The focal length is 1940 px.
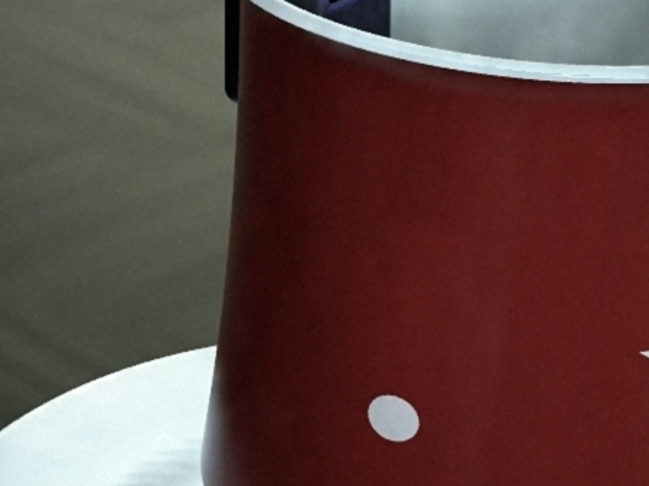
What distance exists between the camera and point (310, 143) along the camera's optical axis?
0.273 m

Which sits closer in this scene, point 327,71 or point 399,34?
point 327,71

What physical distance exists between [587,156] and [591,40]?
0.267 ft

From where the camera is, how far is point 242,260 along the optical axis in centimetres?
29.8

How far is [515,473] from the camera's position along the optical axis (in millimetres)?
279

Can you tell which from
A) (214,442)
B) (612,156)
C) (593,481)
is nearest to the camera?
(612,156)

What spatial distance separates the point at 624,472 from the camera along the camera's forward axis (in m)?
0.282

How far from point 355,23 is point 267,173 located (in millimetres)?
43

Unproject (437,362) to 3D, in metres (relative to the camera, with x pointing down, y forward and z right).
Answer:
(0.017, 0.274, 0.016)

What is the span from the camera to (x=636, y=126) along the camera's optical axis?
0.846ft

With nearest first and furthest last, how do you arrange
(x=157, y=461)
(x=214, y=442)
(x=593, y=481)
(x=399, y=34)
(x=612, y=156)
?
(x=612, y=156)
(x=593, y=481)
(x=214, y=442)
(x=399, y=34)
(x=157, y=461)

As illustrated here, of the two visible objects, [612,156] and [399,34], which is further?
[399,34]

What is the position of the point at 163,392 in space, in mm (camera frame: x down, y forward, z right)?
(31, 401, -33)

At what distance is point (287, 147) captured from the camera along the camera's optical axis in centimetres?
27.8

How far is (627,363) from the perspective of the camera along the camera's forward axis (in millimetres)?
275

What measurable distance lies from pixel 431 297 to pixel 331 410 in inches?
1.04

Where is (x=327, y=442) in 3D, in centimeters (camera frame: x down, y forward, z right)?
(3.0, 28.7, 0.0)

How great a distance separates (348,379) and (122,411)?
0.121 meters

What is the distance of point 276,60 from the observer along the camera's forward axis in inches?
10.83

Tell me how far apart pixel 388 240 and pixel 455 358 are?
1.9 cm

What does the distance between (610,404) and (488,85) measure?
5.3 cm

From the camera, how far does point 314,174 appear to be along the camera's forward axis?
0.900 ft

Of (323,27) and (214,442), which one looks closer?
(323,27)
